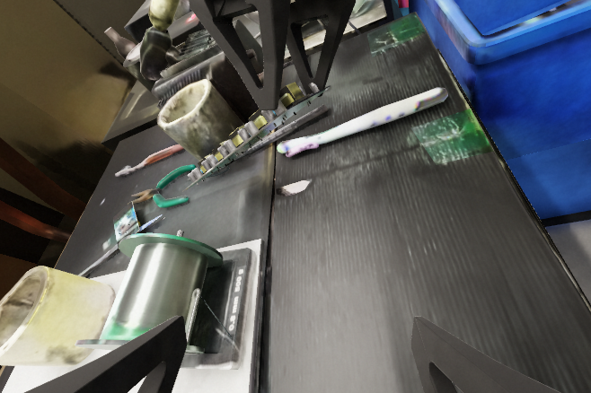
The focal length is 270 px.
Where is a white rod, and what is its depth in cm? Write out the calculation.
Pixel: (357, 125)
Opposite edges: (279, 151), (448, 92)
Span in pixels = √((448 - 279)² + (151 - 92)²) = 179 px
Physical span ≈ 20.5 cm
Distance from the camera = focal length · physical span / span in pixels = 270 · 20.5 / 179 = 30.9 cm
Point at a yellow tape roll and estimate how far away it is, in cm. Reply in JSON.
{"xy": [42, 337], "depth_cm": 27.0}
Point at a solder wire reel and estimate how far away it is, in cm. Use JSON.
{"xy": [225, 283], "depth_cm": 27.3}
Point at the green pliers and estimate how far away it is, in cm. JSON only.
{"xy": [148, 192], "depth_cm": 44.1}
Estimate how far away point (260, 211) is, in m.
0.33
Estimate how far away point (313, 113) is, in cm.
37.1
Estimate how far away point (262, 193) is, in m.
0.34
